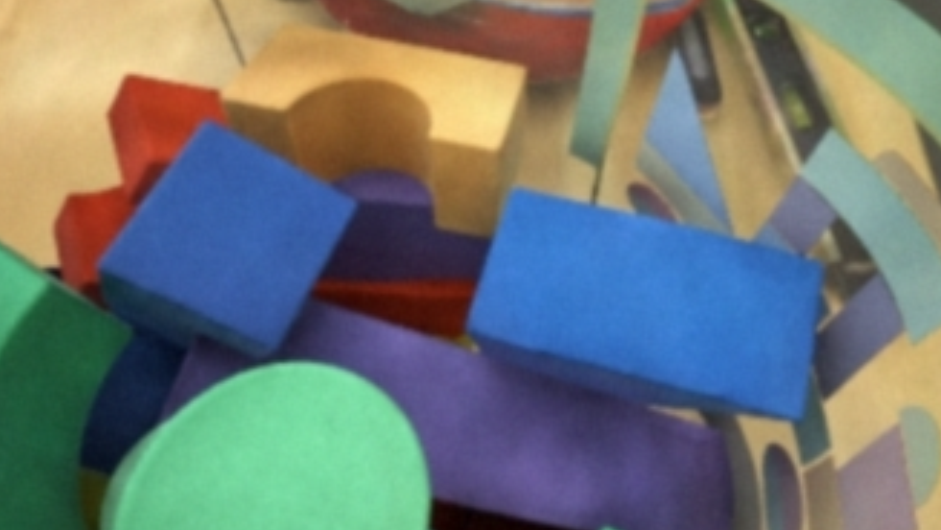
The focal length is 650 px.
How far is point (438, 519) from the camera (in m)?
0.201
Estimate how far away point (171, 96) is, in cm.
20.2
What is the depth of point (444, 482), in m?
0.164
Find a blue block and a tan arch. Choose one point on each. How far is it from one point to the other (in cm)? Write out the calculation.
Blue block: at (240, 203), depth ≈ 13.9 cm
Tan arch: at (355, 93), depth ≈ 18.4 cm
Difference in the image plane ≈ 3.2 cm
Depth difference = 18.4 − 13.9 = 4.5 cm
Distance = √(difference in the image plane² + depth difference²) = √(3.2² + 4.5²) = 5.5 cm
